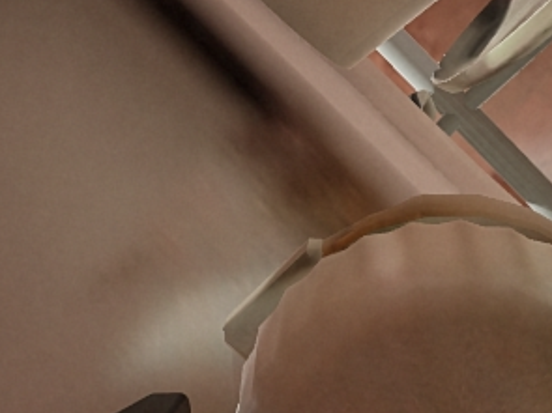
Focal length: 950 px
The surface at <307, 410> appears at a camera distance of 94 mm.
From the camera's viewpoint, the farther of the surface at <440, 92> and the surface at <137, 90> is the surface at <440, 92>.
Between the surface at <403, 36> and the surface at <234, 60>, the one more in the foreground is the surface at <234, 60>.
